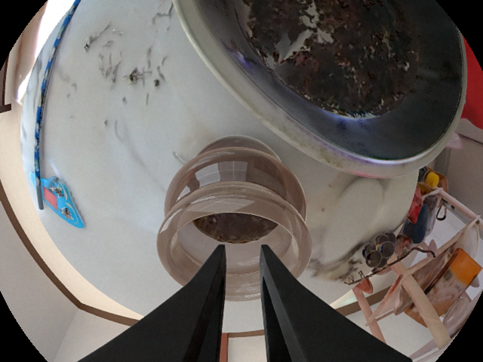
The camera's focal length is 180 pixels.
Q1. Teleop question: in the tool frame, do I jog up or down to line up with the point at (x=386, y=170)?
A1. up

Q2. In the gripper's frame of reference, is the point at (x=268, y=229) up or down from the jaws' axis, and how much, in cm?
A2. down by 1.8

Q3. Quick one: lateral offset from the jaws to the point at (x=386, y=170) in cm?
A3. right by 9.7

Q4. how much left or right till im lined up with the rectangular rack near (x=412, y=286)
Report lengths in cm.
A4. right by 31.7

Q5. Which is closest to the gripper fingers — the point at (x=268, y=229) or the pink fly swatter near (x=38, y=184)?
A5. point at (x=268, y=229)

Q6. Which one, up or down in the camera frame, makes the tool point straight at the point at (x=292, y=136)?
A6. up

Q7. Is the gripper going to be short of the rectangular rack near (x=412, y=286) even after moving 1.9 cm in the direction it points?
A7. yep

